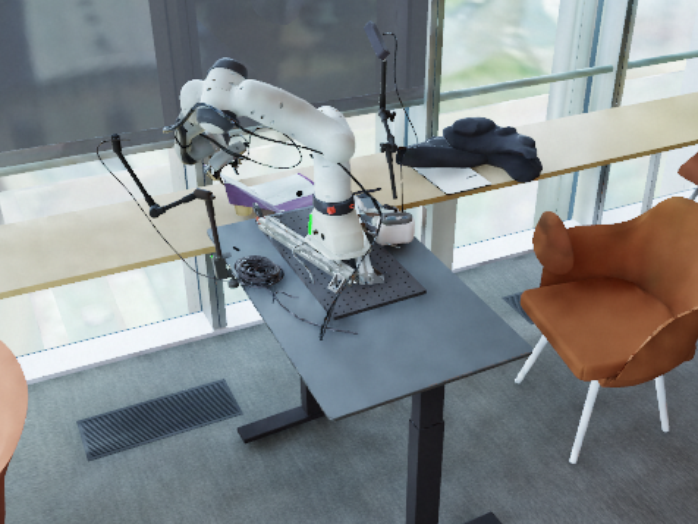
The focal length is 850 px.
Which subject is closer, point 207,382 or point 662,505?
point 662,505

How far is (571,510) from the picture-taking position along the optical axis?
2845mm

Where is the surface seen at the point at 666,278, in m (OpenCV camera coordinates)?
(1.178, 0.060, 3.101)

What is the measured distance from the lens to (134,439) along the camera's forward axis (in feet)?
10.381

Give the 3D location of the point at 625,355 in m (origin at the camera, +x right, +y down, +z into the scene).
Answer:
(0.938, 0.318, 2.840)

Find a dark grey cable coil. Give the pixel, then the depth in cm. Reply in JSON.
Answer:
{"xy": [274, 272], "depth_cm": 253.7}

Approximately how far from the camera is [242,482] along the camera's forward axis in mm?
2977

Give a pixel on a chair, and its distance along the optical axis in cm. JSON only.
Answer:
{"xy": [618, 294], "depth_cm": 316.2}

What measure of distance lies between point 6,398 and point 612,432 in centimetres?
212.0

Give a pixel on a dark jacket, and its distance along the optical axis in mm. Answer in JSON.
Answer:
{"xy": [459, 147], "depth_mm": 3432}

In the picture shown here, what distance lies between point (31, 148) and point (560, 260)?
194.7 cm

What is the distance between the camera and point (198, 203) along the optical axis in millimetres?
3188

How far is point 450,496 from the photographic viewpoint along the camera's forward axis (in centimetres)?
290.4

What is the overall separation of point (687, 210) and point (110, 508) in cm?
229.1

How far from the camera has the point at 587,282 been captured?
323.3 centimetres

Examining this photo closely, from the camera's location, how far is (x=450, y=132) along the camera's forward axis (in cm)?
347.6

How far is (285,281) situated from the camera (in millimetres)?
2545

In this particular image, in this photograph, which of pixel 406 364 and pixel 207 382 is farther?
pixel 207 382

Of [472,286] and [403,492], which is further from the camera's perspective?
[472,286]

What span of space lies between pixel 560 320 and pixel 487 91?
4.009 ft
